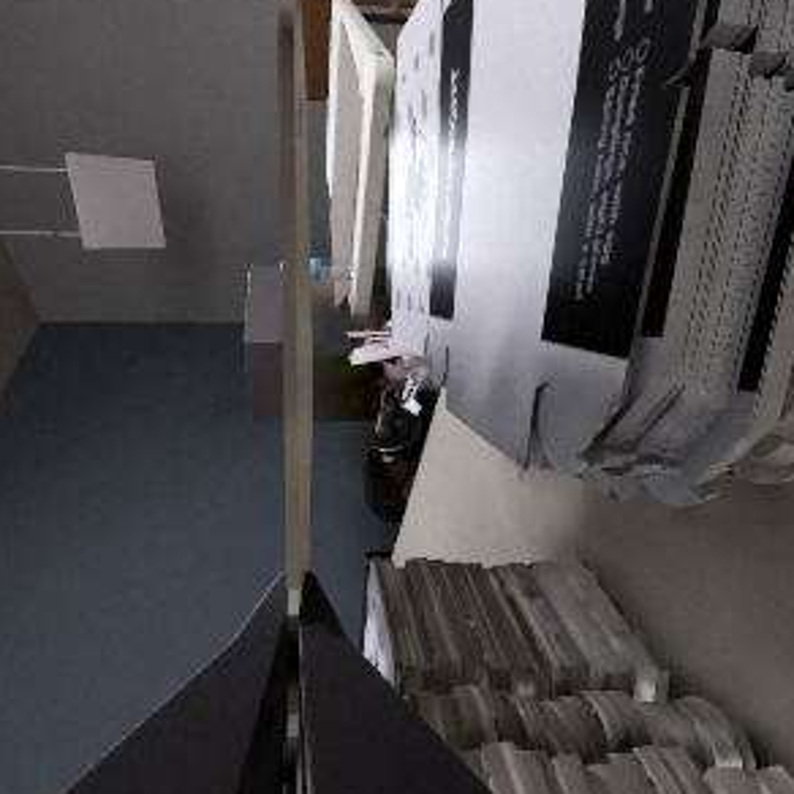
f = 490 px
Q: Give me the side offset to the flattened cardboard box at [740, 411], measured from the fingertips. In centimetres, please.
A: right 12.5 cm
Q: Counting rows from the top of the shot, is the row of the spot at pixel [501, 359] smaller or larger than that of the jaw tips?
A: smaller
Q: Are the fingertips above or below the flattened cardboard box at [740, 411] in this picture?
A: below
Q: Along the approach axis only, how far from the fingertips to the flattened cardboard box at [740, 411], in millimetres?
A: ~37 mm
